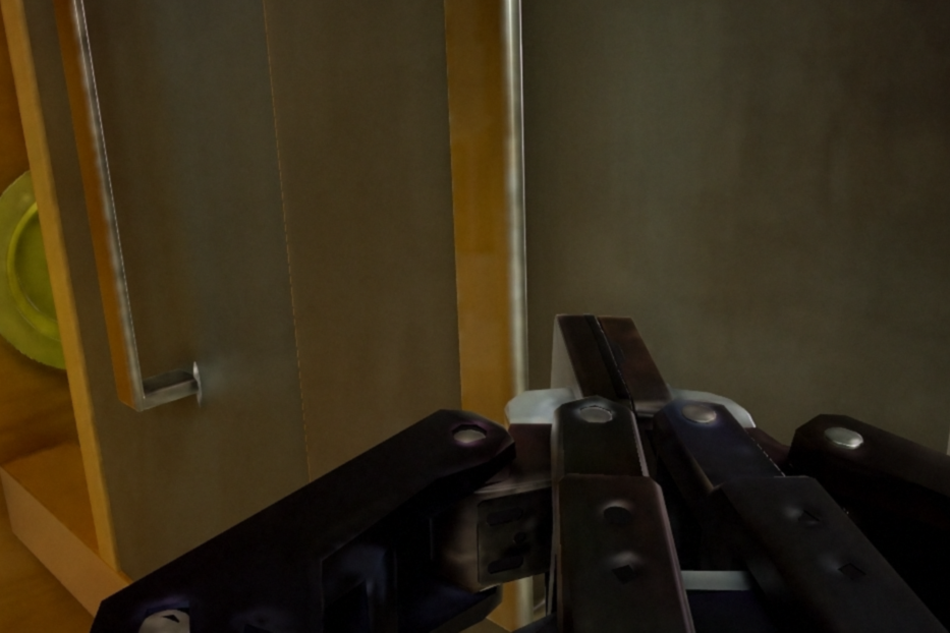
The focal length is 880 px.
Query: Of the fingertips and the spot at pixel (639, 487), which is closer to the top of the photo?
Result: the fingertips
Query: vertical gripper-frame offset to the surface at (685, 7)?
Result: 63 mm up
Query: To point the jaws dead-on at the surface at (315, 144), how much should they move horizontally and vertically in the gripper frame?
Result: 70 mm left, 15 mm up
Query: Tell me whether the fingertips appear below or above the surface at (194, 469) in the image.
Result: above
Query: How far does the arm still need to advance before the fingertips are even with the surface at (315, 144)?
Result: 138 mm
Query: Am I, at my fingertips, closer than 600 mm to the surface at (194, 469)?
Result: yes
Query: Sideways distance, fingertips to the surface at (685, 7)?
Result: 23 mm right
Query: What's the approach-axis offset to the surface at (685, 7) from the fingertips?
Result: 42 mm
